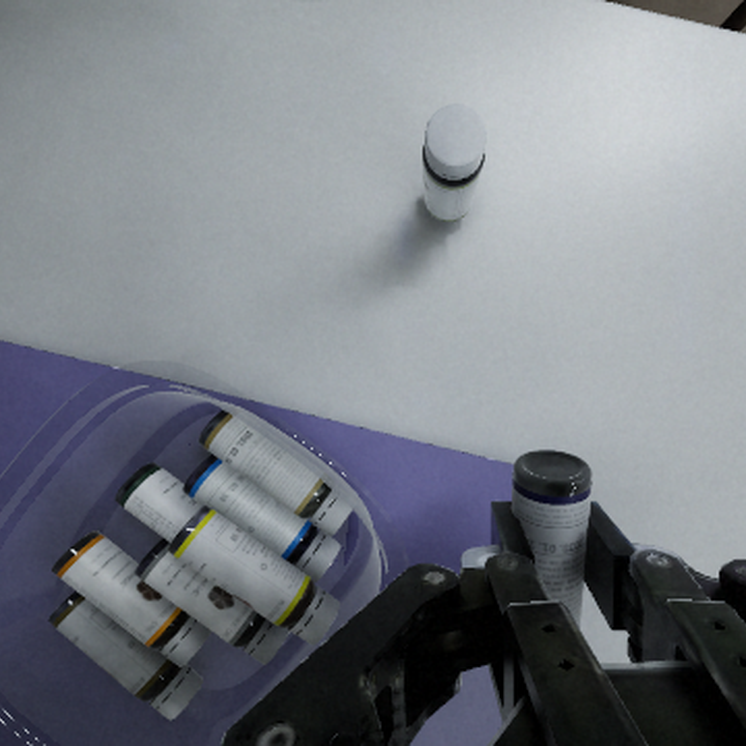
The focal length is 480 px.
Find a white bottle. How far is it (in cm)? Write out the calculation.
Location: (77, 614)
Opposite edges: (64, 602), (164, 687)
Size in the image = √((164 - 64)² + (687 - 602)²) = 131 px
Real size ≈ 6.3 cm
Distance = focal length · real size / size in the image = 480 · 6.3 / 131 = 23.1 cm
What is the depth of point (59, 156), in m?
0.238
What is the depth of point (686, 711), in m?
0.075
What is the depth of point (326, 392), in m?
0.247
